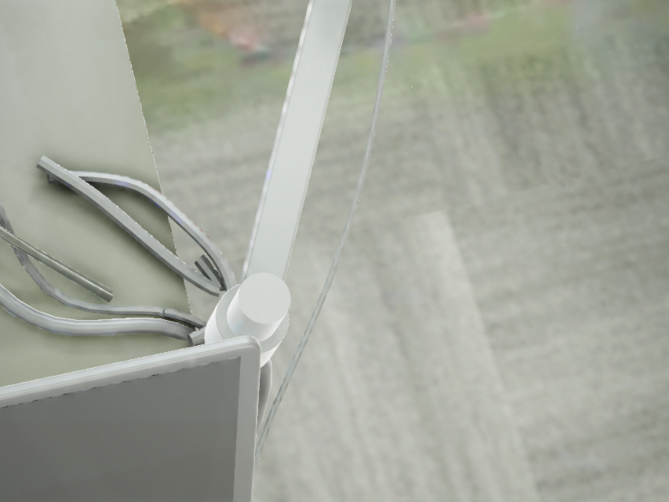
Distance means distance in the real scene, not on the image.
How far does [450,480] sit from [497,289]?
0.652 ft

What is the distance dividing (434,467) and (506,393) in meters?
0.105

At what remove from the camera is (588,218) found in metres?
2.478

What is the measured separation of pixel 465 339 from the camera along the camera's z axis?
241.5cm

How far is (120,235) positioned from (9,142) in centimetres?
9.3

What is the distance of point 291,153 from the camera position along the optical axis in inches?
53.18

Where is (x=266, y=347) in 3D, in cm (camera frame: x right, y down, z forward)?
(-3.7, 5.2, 133.4)

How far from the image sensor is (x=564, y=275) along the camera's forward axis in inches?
96.64

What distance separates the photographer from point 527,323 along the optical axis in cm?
243.2

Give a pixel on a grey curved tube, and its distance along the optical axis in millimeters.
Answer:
(173,314), 1572 millimeters

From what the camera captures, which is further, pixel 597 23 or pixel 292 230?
pixel 597 23

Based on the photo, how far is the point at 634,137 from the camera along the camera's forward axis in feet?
8.246

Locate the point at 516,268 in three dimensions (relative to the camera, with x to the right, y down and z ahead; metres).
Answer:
(0.179, 0.017, 2.447)

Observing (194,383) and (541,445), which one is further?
(541,445)

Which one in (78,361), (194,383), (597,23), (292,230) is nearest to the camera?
(194,383)

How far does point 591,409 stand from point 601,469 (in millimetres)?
60

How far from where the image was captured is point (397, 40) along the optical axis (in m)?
2.495

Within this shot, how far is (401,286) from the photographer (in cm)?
241.9
